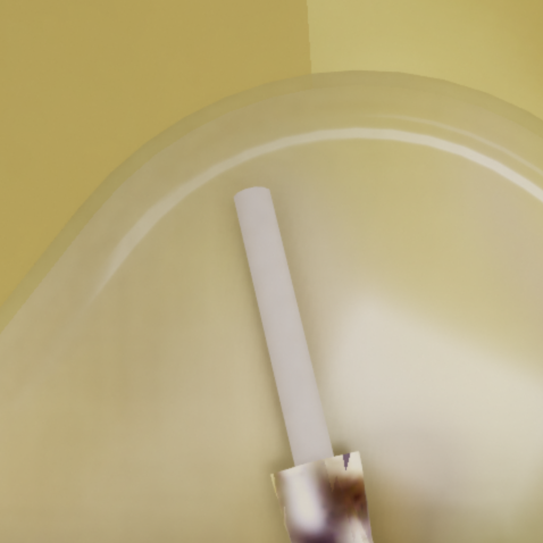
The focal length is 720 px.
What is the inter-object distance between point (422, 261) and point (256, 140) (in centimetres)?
2.4

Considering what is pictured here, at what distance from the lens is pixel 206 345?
0.276 feet

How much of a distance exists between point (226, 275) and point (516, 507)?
0.140 feet

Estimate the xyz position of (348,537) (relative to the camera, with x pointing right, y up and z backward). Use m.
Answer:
(0.008, -0.026, -0.069)

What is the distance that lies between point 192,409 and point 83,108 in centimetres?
3.4

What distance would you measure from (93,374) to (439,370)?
39 mm

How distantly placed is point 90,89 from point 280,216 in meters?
0.025

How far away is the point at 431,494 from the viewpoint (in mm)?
80

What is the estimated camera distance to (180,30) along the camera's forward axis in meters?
0.071

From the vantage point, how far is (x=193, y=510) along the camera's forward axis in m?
0.081

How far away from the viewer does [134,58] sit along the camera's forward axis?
0.235 feet

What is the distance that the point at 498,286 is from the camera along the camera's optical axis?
0.083 meters

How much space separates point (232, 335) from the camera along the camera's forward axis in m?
0.084

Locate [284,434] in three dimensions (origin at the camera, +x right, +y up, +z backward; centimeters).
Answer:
(0.2, -1.9, -8.2)

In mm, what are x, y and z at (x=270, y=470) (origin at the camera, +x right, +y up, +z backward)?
(0, -23, -81)

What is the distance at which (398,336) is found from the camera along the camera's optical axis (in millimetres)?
83

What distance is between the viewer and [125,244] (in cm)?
8.7
